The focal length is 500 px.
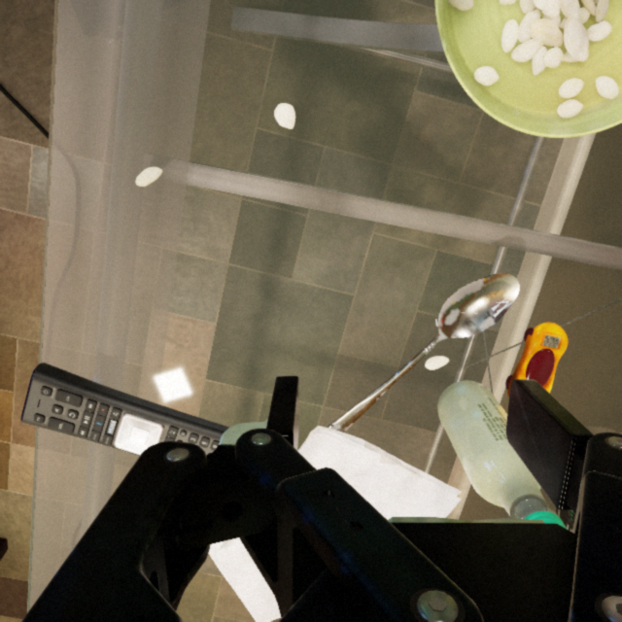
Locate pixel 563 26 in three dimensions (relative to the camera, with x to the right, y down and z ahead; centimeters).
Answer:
(17.0, -19.1, 33.5)

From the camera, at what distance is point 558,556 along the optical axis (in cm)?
8.5

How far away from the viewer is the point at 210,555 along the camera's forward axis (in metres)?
0.477

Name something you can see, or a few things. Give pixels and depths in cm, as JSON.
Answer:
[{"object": "metal spoon", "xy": [457, 322], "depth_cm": 40.6}, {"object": "green plate", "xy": [467, 36], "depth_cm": 33.8}, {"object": "pumpkin seed", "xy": [507, 45], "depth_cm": 33.8}]

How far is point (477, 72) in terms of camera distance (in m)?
0.343

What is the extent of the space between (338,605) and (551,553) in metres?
0.039

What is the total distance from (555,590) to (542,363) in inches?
13.96

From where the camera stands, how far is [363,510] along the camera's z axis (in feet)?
0.278

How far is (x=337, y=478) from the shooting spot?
0.305 ft

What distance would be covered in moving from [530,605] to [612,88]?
14.98 inches

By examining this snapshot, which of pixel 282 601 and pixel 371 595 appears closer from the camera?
pixel 371 595

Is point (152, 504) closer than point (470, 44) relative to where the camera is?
Yes

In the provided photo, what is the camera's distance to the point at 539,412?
14.0 cm

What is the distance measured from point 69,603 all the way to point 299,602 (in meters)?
0.034

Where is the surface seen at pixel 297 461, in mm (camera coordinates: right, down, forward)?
(-3, 32, 106)

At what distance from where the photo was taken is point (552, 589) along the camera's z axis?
0.255 ft

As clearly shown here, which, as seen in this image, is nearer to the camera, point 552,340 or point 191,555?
point 191,555

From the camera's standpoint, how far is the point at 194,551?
0.373 feet
